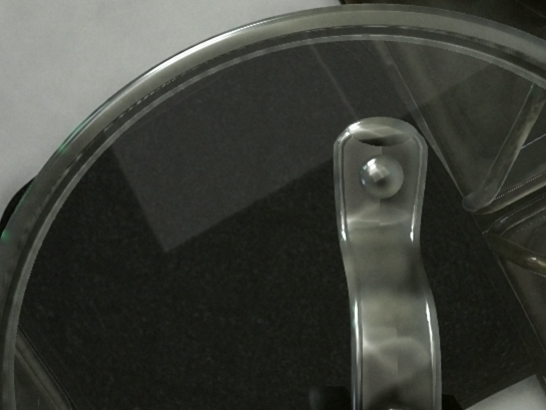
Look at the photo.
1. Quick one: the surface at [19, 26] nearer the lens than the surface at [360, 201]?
No.
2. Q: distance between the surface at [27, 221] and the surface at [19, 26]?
17.2cm.
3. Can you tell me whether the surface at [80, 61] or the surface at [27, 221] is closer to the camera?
The surface at [27, 221].
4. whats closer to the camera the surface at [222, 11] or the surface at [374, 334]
The surface at [374, 334].
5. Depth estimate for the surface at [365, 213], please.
16.9cm.
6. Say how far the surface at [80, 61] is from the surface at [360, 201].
19.1cm.
